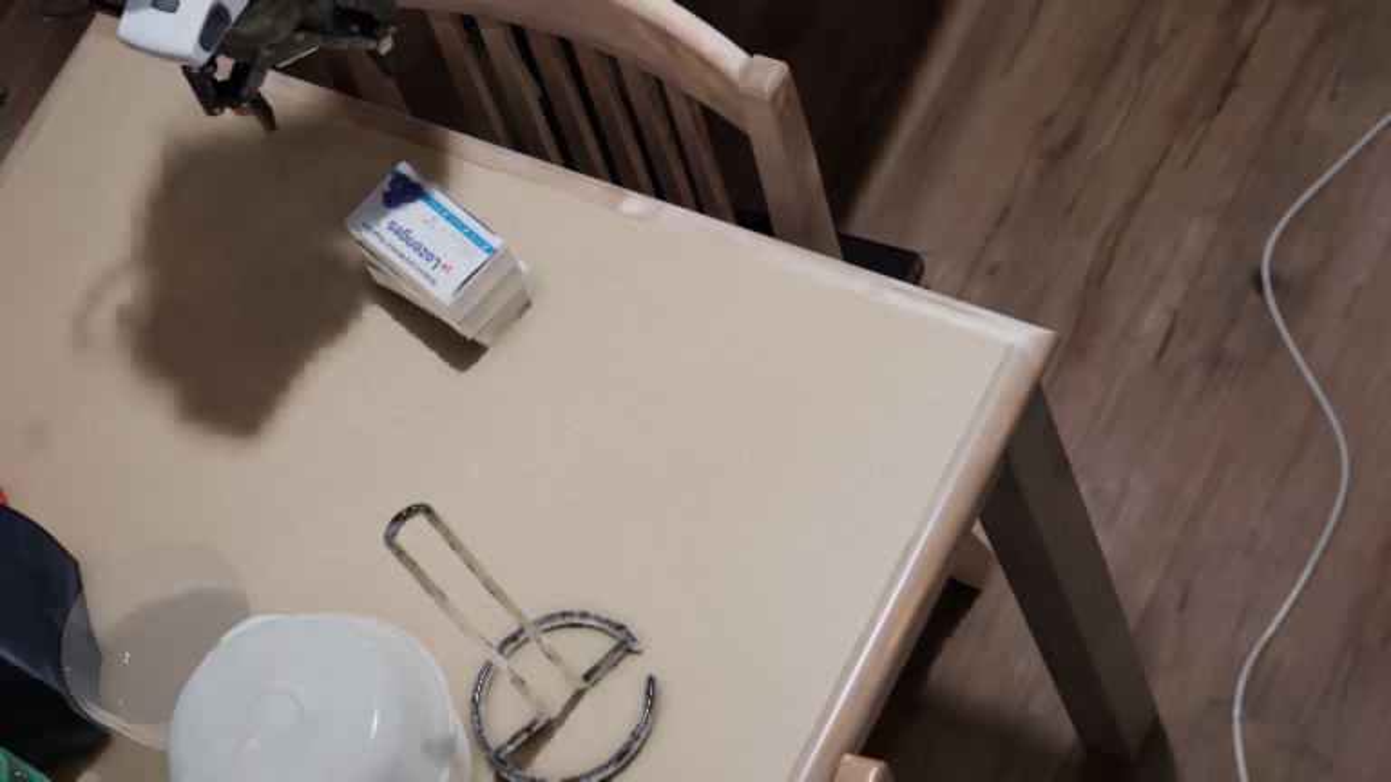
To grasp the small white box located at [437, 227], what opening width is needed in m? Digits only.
0.07
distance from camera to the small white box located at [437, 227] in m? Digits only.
2.26
